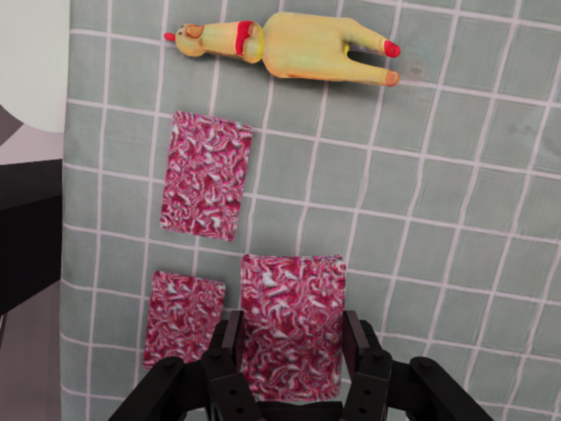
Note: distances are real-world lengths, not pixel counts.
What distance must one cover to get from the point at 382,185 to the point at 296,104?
0.09m

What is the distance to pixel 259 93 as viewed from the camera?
9.91 inches

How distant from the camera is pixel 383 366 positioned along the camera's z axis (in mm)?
147

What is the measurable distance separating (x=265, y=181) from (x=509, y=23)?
193 mm

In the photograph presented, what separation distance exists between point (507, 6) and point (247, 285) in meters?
0.24

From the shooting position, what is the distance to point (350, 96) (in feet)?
0.82

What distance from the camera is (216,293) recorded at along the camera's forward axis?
0.28 m

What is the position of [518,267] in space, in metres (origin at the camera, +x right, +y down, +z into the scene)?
(0.179, 0.043, 0.270)

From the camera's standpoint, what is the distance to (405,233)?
10.59 inches

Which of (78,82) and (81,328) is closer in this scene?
(78,82)

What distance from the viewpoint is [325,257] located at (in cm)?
18.4

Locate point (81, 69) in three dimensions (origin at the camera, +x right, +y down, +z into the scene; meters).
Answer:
(-0.140, -0.099, 0.254)

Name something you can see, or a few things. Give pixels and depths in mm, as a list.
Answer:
- yellow rubber chicken (281,50): 219 mm
- pink patterned rectangle (209,191): 261 mm

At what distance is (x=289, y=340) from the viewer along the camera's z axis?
0.642 feet

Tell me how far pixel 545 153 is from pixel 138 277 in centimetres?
31.3

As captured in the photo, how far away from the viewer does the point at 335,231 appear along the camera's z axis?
0.27m

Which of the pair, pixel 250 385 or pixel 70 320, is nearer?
pixel 250 385

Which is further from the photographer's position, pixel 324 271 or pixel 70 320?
pixel 70 320
